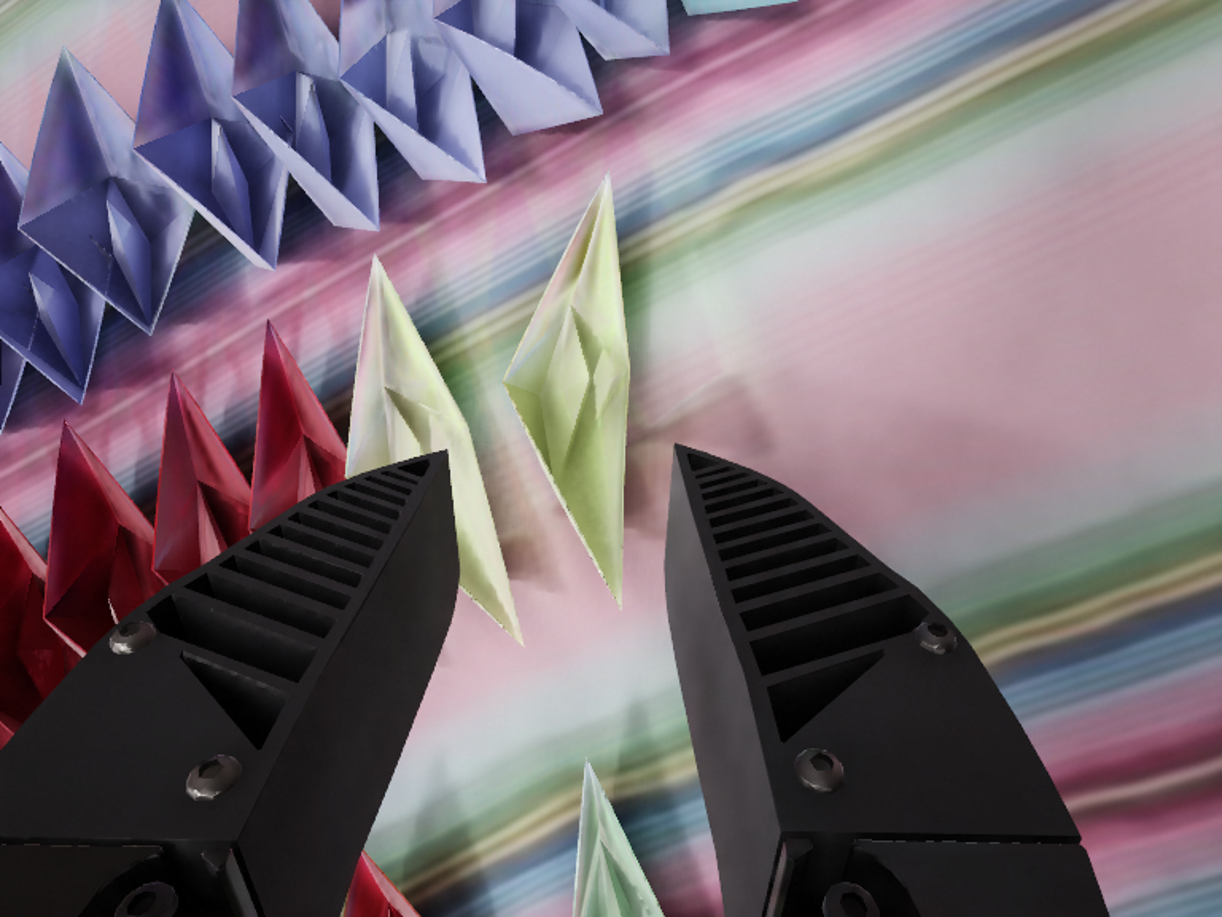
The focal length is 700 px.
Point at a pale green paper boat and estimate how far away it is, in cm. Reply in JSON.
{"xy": [554, 363], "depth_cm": 16.2}
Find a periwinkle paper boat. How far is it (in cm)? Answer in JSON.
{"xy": [131, 220], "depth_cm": 18.4}
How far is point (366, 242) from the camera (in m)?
0.180
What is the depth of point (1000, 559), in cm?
14.2
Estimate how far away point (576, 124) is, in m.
0.171
